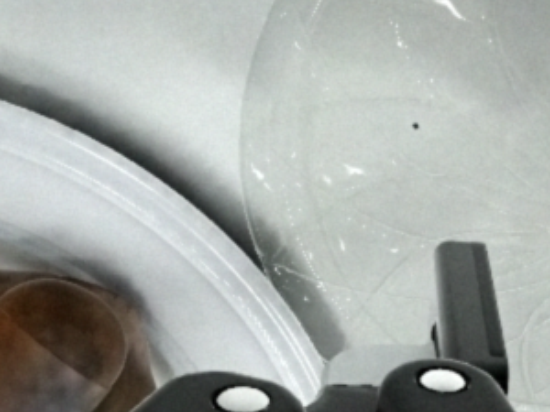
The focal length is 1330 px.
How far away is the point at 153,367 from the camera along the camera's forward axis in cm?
26.3

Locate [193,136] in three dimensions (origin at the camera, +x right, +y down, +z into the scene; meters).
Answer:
(-0.015, -0.013, 0.248)

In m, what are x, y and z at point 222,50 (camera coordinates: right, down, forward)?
(-0.009, -0.028, 0.242)

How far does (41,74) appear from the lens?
9.71 inches

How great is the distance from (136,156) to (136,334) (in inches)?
1.30

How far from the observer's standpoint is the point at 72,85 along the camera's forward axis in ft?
0.810

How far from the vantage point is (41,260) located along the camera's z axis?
0.256 metres

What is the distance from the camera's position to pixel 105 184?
0.240 metres

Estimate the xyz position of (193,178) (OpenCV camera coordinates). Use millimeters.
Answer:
(-15, -5, 251)

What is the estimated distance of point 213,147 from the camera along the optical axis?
9.79 inches

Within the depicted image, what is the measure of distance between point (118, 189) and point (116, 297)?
0.070 feet

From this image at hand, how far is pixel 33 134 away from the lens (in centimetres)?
23.8

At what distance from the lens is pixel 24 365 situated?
9.17 inches

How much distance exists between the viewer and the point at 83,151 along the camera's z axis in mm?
238
